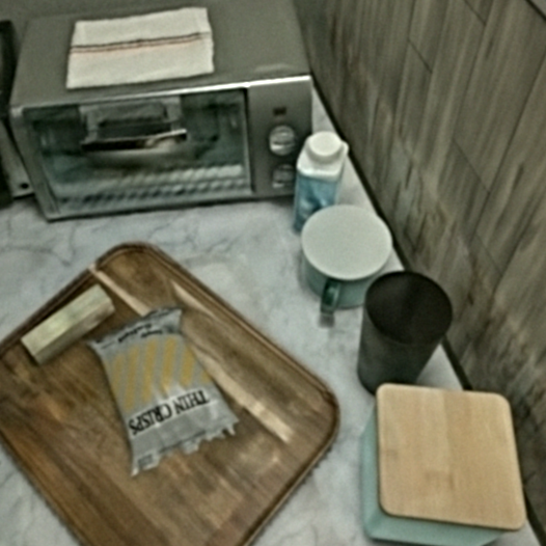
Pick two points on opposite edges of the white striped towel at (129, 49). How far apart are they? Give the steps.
Physical span ~ 19.5 cm
Edges: (68, 56), (211, 40)
Span in pixels = sqrt((211 - 68)**2 + (56 - 40)**2) = 144 px
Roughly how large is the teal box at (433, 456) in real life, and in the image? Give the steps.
Physical span ~ 12.3 cm
Edges: (377, 451), (517, 464)
Span in pixels = sqrt((517 - 377)**2 + (464 - 451)**2) = 141 px
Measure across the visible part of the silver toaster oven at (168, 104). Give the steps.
Physical span ~ 39.5 cm
Edges: (9, 122), (312, 88)
Span in pixels = sqrt((312 - 9)**2 + (122 - 88)**2) = 305 px
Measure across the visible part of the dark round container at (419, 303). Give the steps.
Physical span ~ 8.5 cm
Edges: (361, 329), (443, 339)
Span in pixels = sqrt((443 - 361)**2 + (339 - 329)**2) = 83 px
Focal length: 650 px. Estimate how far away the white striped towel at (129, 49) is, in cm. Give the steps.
Depth = focal length * physical span / span in pixels = 650 * 19.5 / 144 = 88.0 cm
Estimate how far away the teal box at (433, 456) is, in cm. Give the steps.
Depth = focal length * physical span / span in pixels = 650 * 12.3 / 141 = 56.7 cm
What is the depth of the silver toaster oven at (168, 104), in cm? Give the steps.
Depth = focal length * physical span / span in pixels = 650 * 39.5 / 305 = 84.2 cm
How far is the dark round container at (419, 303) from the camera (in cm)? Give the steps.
Depth = focal length * physical span / span in pixels = 650 * 8.5 / 83 = 66.6 cm
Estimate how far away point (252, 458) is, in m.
0.73
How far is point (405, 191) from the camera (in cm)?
83.5
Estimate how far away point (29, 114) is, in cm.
83.8
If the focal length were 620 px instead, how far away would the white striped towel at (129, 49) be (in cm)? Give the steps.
Depth = focal length * physical span / span in pixels = 620 * 19.5 / 144 = 84.0 cm
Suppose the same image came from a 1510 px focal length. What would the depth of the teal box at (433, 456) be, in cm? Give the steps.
Depth = focal length * physical span / span in pixels = 1510 * 12.3 / 141 = 131.7 cm
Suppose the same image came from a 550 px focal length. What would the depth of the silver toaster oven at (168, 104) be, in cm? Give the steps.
Depth = focal length * physical span / span in pixels = 550 * 39.5 / 305 = 71.2 cm
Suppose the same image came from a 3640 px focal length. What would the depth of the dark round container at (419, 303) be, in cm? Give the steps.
Depth = focal length * physical span / span in pixels = 3640 * 8.5 / 83 = 372.8 cm
